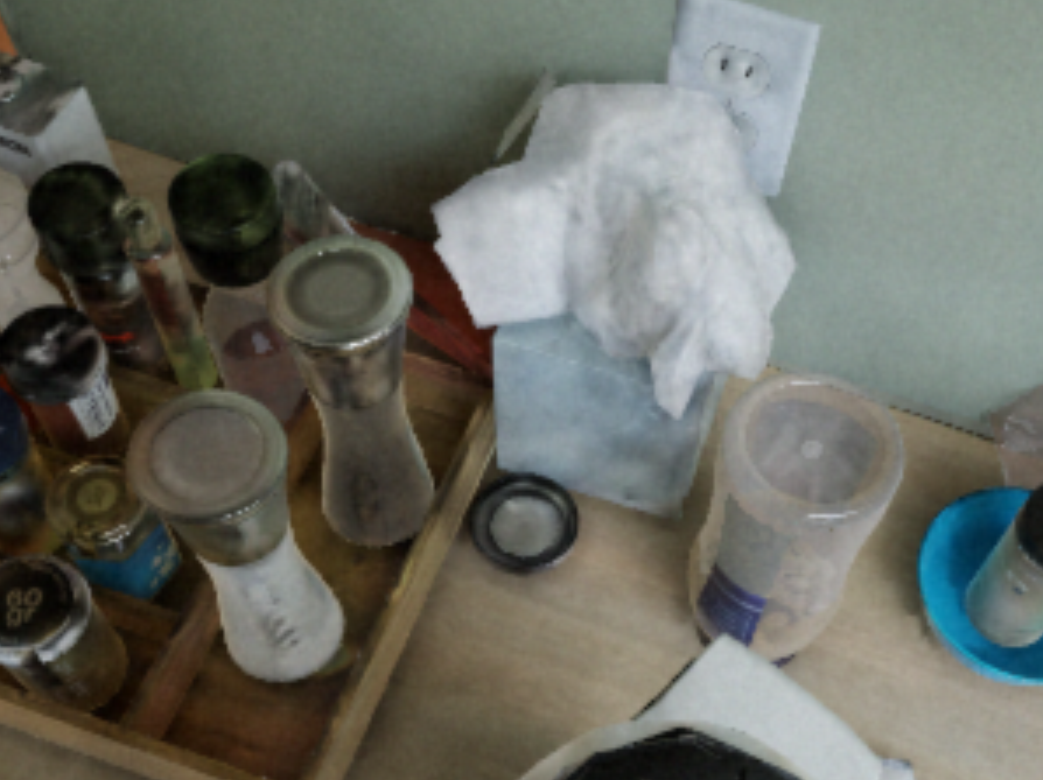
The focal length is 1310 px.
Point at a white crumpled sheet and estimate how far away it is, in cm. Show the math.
Location: (589, 229)
Endpoints: (582, 321), (687, 91)
Size in the image = √((687 - 582)² + (321 - 91)²) = 253 px
True size ≈ 12.3 cm
Depth = focal length · true size / size in the image = 1310 · 12.3 / 253 = 63.7 cm
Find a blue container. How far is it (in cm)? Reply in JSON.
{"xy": [971, 522], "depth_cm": 75.0}
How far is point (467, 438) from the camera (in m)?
0.721
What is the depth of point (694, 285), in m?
0.597
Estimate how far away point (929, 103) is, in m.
0.621
